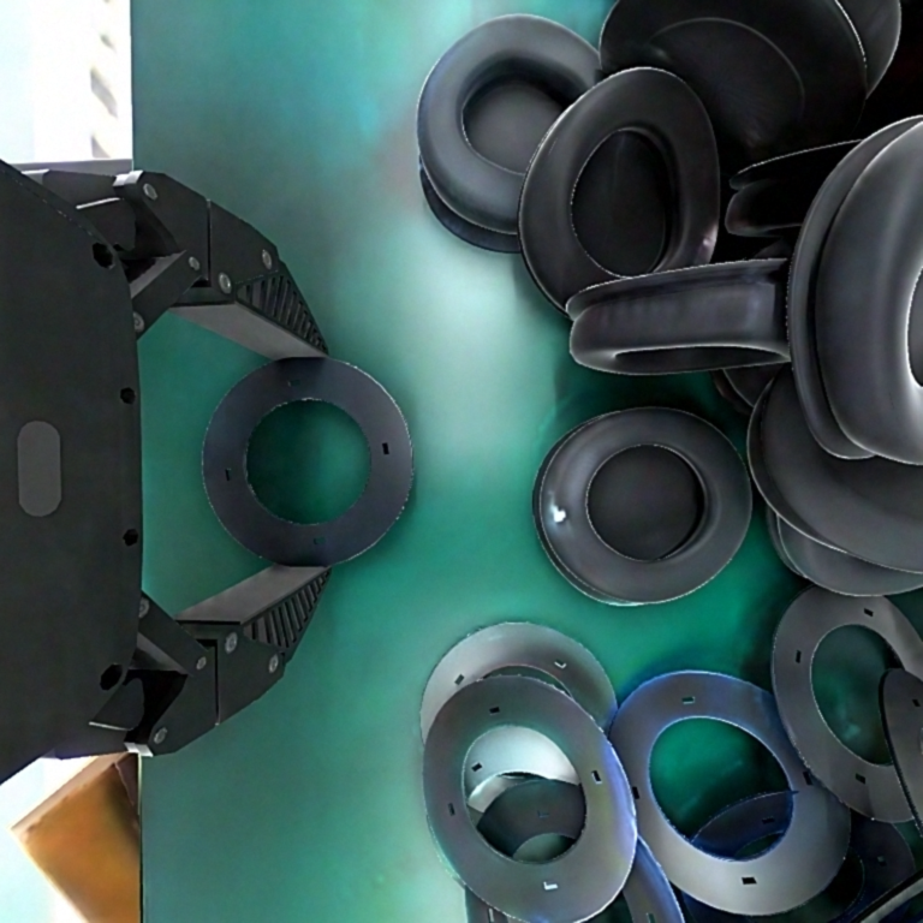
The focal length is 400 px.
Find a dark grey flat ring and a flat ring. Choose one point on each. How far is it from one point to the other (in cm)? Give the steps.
Dark grey flat ring: at (222, 499), depth ≈ 18.2 cm
Flat ring: at (790, 631), depth ≈ 18.0 cm
Difference in the image plane ≈ 26.3 cm
Depth difference = 18.2 - 18.0 = 0.2 cm
Straight-line distance = sqrt(difference in the image plane^2 + depth difference^2) = sqrt(26.3^2 + 0.2^2) = 26.3 cm
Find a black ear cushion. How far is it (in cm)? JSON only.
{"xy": [679, 317], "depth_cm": 12.1}
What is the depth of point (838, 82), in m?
0.13
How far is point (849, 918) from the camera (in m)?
0.18
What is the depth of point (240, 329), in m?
0.14
